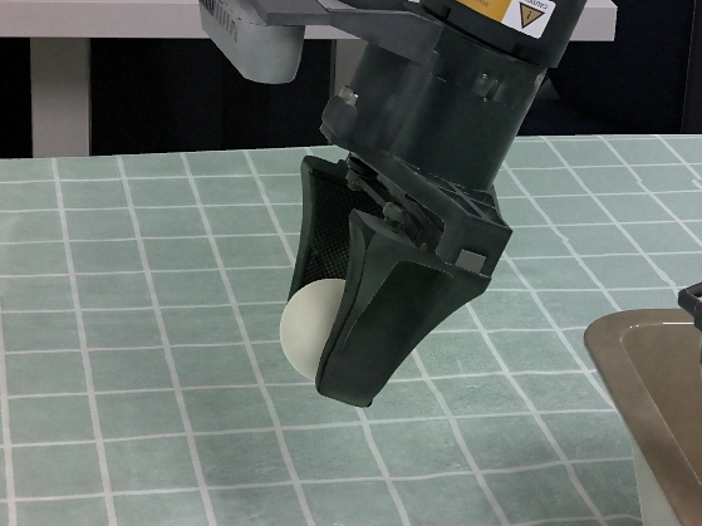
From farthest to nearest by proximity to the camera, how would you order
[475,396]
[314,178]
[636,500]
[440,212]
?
[475,396] → [636,500] → [314,178] → [440,212]

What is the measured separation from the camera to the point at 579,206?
1.148 meters

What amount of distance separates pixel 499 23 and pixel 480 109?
0.105 ft

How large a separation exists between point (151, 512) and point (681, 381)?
222mm

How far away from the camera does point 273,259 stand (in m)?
1.050

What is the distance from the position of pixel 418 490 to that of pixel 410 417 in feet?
0.204

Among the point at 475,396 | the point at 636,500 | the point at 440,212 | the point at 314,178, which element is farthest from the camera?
the point at 475,396

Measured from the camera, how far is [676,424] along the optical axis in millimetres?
777

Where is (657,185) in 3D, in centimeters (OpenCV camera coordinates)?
(18.9, -4.8, 118.9)

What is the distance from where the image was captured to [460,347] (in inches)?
37.47

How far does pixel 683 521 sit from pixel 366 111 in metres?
0.184

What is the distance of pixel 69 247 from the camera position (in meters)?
1.052

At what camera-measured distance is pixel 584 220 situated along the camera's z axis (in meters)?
1.127

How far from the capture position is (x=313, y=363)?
721mm

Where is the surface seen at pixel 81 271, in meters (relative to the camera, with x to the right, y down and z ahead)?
(-0.143, 0.005, 1.022)

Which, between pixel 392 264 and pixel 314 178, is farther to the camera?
pixel 314 178

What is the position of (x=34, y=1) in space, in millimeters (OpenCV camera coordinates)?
(-252, -208, 1530)

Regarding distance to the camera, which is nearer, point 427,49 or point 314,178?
point 427,49

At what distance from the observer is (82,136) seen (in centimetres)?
171.9

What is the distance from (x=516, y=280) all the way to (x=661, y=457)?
0.381 meters

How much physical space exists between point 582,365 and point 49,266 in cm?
29.0

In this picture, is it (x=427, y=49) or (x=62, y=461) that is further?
(x=62, y=461)

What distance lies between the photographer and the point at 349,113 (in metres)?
0.689
